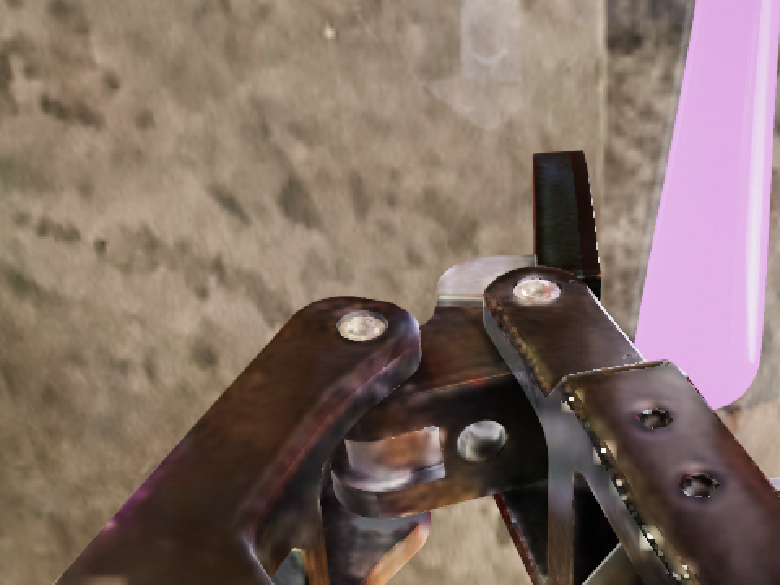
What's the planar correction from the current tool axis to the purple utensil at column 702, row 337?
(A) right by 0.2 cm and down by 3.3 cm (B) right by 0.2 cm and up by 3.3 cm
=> (A)
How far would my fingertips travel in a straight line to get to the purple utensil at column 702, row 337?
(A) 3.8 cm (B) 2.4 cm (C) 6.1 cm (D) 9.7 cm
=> (A)
